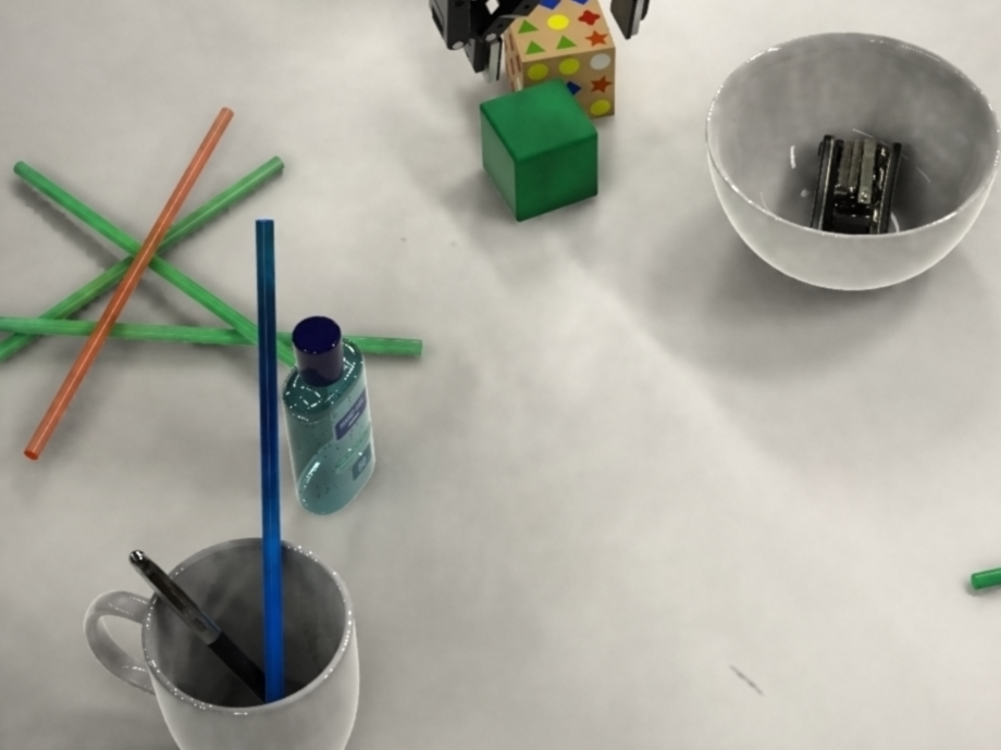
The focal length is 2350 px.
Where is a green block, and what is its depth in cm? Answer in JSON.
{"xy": [540, 153], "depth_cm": 126.1}
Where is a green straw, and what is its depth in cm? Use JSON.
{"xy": [194, 333], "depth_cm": 123.0}
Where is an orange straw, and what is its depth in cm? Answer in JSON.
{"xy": [172, 212], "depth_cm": 127.0}
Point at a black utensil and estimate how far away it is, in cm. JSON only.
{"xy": [220, 640], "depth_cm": 103.0}
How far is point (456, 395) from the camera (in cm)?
121.7
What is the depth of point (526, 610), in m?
1.130
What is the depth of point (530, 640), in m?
1.118
